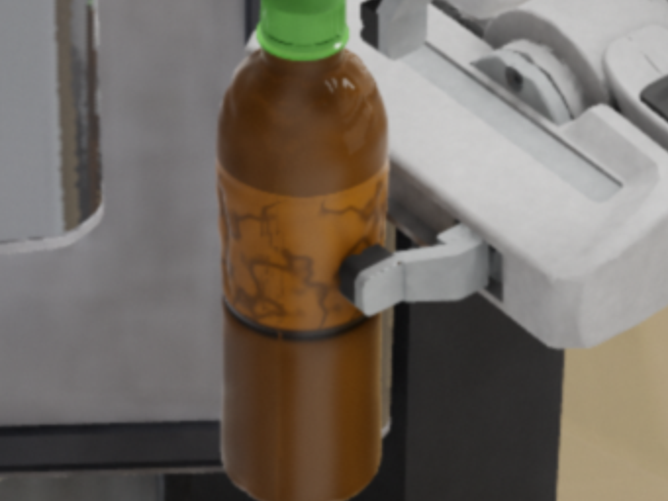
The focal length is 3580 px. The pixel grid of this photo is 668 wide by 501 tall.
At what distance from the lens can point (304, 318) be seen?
4.240ft

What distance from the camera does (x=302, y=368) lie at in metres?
1.31

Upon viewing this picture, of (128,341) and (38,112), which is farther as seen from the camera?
(128,341)

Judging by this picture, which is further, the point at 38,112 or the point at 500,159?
the point at 500,159

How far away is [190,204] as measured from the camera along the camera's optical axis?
5.291 feet

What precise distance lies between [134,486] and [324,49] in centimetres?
81.0

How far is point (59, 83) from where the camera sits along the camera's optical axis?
46.47 inches

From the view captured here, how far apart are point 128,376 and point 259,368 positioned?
365mm

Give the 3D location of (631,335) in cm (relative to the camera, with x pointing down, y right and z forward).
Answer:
(6.8, 23.8, 286.8)

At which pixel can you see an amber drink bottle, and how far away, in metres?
(332, 132), 1.251 metres

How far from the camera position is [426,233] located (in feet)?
4.34

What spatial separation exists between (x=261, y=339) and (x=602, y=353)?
5.136 ft

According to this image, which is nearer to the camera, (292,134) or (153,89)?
(292,134)

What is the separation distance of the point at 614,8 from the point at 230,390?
0.20 meters

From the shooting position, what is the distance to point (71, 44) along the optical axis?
46.28 inches

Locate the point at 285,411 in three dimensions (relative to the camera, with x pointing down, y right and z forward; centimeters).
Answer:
(5.9, -1.8, 131.9)

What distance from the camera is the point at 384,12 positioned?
120.3 cm

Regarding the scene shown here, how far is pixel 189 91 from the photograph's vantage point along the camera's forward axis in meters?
1.57
